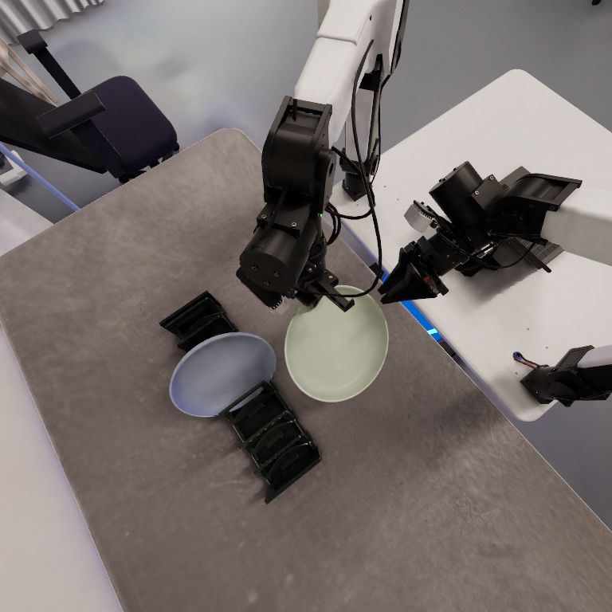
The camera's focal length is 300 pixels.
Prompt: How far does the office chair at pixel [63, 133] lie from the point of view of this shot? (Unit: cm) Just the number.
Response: 114.9

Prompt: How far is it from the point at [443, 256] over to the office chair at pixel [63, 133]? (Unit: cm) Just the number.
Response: 147.1

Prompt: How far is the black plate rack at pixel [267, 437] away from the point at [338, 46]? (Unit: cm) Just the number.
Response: 59.4

